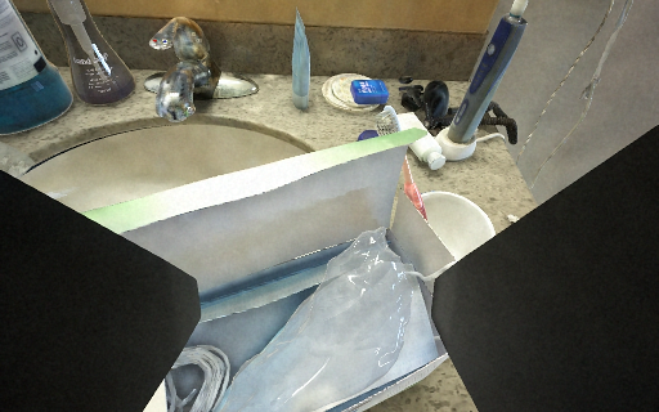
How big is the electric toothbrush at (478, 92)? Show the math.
Real size ≈ 15.0 cm
Edge pixels: (454, 142), (516, 18)
Size in pixels = √((516 − 454)² + (142 − 18)²) = 139 px
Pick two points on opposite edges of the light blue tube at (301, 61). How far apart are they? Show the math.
Real size ≈ 9.6 cm
Edge pixels: (301, 20), (301, 96)
Size in pixels = 96 − 20 = 76 px
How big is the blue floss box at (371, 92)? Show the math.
Real size ≈ 5.6 cm
Edge pixels: (350, 92), (388, 92)
Size in pixels = 388 − 350 = 38 px
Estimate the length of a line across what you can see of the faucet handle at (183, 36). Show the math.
Real size ≈ 5.0 cm
Edge pixels: (176, 54), (190, 19)
Size in pixels = √((190 − 176)² + (54 − 19)²) = 38 px
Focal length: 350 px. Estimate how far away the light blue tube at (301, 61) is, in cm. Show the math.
Distance from the camera = focal length × real size ÷ size in pixels = 350 × 9.6 ÷ 76 = 44.2 cm
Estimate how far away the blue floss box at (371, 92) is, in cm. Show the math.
Distance from the camera = focal length × real size ÷ size in pixels = 350 × 5.6 ÷ 38 = 51.6 cm
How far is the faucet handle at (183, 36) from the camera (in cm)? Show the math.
Distance from the camera = focal length × real size ÷ size in pixels = 350 × 5.0 ÷ 38 = 46.1 cm
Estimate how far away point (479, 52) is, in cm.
54.5
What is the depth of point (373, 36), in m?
0.516
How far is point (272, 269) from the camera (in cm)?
23.5
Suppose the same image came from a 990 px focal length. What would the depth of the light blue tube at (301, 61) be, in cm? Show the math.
Distance from the camera = focal length × real size ÷ size in pixels = 990 × 9.6 ÷ 76 = 125.1 cm
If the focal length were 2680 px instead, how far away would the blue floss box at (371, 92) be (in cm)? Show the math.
Distance from the camera = focal length × real size ÷ size in pixels = 2680 × 5.6 ÷ 38 = 394.9 cm
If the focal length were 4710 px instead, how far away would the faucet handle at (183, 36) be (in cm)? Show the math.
Distance from the camera = focal length × real size ÷ size in pixels = 4710 × 5.0 ÷ 38 = 619.7 cm
